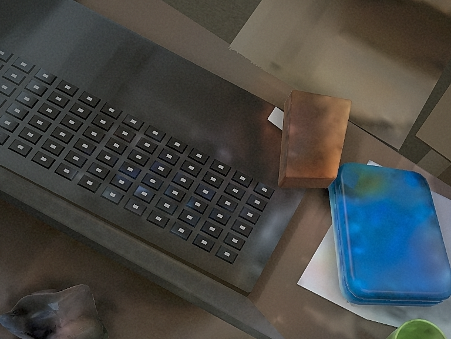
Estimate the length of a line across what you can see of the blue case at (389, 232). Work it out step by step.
Physical size ~ 13.0 cm
Endpoints: (382, 166), (398, 305)
Apparent size = sqrt((398 - 382)**2 + (305 - 166)**2) = 140 px
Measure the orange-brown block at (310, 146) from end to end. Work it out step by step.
Physical size ~ 9.3 cm
Endpoints: (303, 188), (319, 94)
Apparent size = sqrt((319 - 303)**2 + (188 - 94)**2) = 95 px
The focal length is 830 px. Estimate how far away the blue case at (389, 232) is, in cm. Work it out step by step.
Depth = focal length * physical size / apparent size = 830 * 13.0 / 140 = 77.1 cm
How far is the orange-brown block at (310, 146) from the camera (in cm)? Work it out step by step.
Depth = focal length * physical size / apparent size = 830 * 9.3 / 95 = 81.3 cm
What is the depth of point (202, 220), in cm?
73.4
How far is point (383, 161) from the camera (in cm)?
82.2
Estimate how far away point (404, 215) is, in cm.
76.5
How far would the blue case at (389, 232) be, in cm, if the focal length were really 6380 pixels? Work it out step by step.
Depth = focal length * physical size / apparent size = 6380 * 13.0 / 140 = 592.4 cm
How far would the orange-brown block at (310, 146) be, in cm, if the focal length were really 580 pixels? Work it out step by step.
Depth = focal length * physical size / apparent size = 580 * 9.3 / 95 = 56.8 cm
